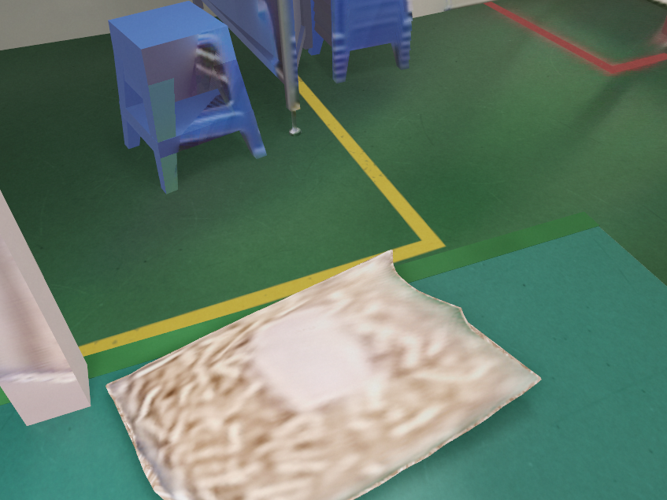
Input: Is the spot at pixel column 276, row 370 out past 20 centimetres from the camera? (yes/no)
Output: Yes.
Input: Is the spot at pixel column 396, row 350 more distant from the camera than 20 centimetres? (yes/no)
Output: Yes.
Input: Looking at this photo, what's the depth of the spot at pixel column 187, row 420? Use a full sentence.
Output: Along the camera's viewing axis, the spot at pixel column 187, row 420 is 35.1 centimetres out.
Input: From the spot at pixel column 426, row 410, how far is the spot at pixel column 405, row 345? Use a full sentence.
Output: Going straight from the spot at pixel column 426, row 410 to the spot at pixel column 405, row 345 covers 4.7 centimetres.
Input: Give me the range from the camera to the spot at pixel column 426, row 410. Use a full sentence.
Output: The camera depth at the spot at pixel column 426, row 410 is 35.6 centimetres.
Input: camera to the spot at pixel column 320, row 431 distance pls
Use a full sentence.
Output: In camera coordinates, the spot at pixel column 320, row 431 has a depth of 34.3 centimetres.
